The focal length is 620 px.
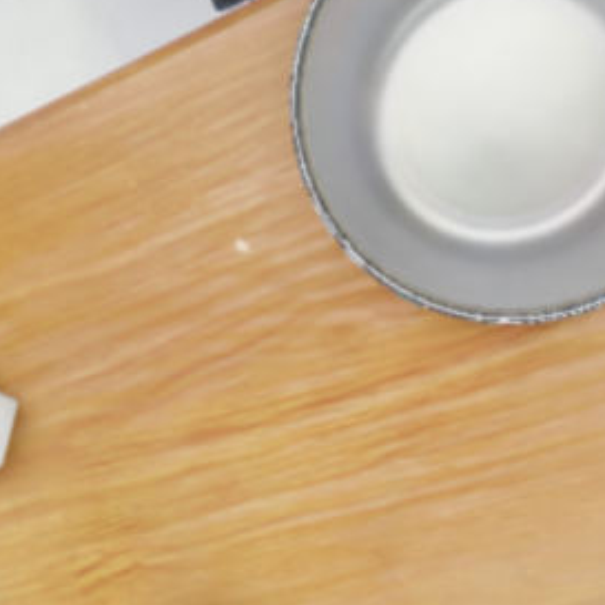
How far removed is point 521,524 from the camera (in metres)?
0.23

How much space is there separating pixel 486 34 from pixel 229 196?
106mm

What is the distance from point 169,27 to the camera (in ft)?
3.26

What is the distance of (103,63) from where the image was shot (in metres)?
1.04

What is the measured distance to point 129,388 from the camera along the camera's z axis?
0.868ft

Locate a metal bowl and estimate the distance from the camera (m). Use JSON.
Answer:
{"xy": [499, 100], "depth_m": 0.199}

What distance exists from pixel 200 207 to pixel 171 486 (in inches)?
4.73

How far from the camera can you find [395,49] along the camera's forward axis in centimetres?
20.4

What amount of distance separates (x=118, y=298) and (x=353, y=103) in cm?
12.3

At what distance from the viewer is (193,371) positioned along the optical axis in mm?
255

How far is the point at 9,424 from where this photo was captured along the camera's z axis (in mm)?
280

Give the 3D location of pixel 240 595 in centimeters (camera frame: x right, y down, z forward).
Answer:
(-2.5, 12.6, 27.5)

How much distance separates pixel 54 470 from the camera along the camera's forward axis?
0.28m

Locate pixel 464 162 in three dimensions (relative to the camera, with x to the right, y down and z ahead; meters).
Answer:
(0.056, -0.048, 0.207)
